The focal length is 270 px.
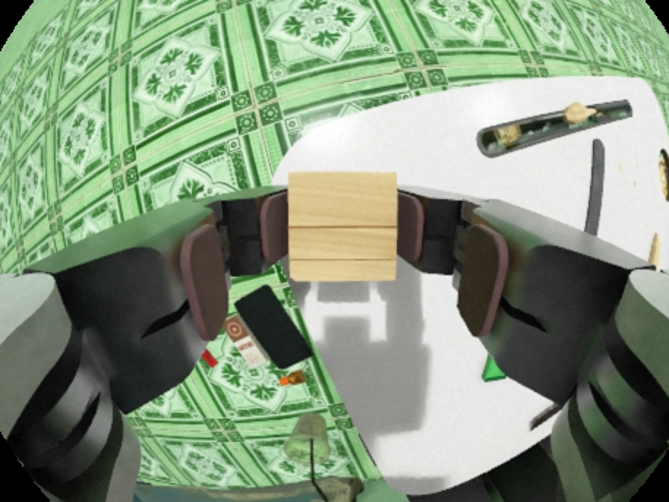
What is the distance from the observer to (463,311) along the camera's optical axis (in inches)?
2.93

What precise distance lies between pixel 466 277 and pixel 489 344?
2.2cm

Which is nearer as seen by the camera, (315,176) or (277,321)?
(315,176)

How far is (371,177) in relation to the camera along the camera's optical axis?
4.36 inches

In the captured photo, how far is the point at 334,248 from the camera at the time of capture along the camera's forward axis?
0.378 ft

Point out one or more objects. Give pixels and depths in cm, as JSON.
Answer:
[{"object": "small rectangular box", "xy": [255, 354], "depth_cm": 62.2}, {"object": "pale rectangular wood block", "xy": [350, 230], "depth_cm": 11.4}, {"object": "clear plastic cup", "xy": [306, 420], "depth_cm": 62.5}, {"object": "dark grey flat strip", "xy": [599, 170], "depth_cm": 22.3}, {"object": "black phone", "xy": [268, 312], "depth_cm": 61.7}]

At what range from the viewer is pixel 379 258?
11.6cm

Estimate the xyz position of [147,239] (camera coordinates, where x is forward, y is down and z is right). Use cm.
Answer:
(4.6, -0.2, -3.8)

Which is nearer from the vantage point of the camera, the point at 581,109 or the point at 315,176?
the point at 315,176

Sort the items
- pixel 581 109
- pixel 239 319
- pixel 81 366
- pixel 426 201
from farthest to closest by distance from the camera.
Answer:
pixel 239 319, pixel 581 109, pixel 426 201, pixel 81 366

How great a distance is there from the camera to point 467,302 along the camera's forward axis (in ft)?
0.235

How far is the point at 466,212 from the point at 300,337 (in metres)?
0.596

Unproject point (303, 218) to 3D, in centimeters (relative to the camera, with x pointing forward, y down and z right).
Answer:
(11.3, -1.4, -1.3)

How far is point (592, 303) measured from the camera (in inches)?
1.36

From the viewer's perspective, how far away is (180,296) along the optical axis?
0.054m

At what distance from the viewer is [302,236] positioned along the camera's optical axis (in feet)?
0.375

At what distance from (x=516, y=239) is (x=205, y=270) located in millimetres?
75

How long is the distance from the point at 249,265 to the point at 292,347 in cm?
57.5
